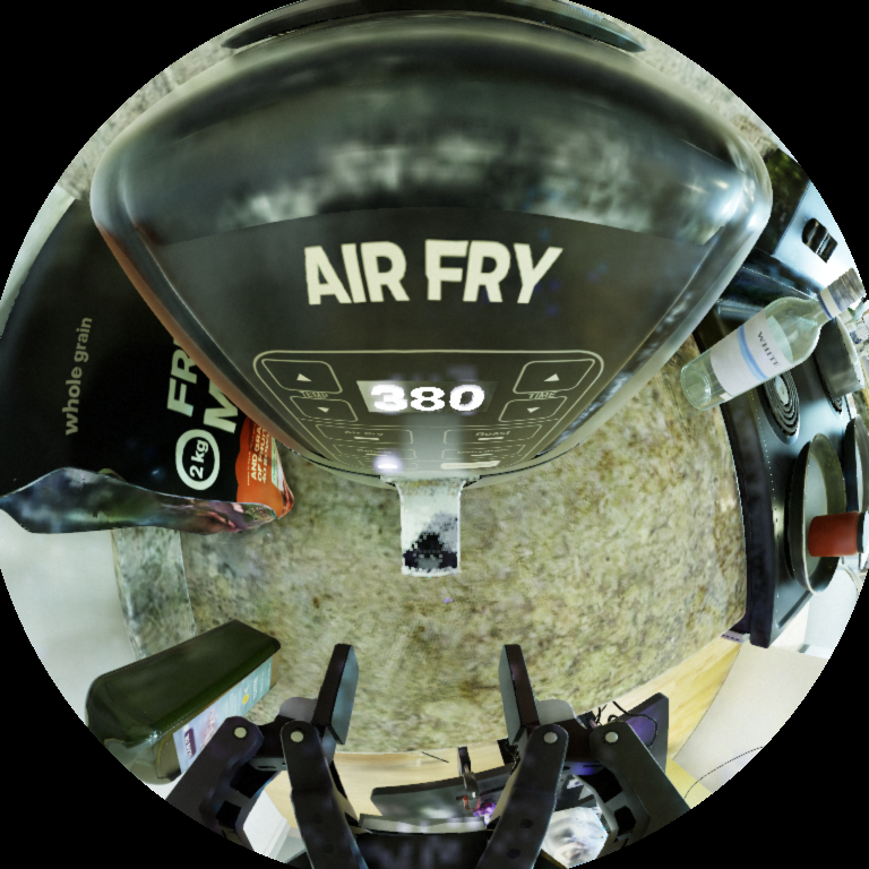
The dark bottle near (237, 677) lies ahead of the gripper tips, along the gripper axis, by 4.2 cm.
The approach-axis offset between the TCP and the clear bottle near (707, 377) is 21.9 cm.
The point at (421, 448) sits 8.5 cm from the gripper's fingertips.
Measured left/right from the fingertips, the dark bottle near (237, 677) sits 16.9 cm to the left.
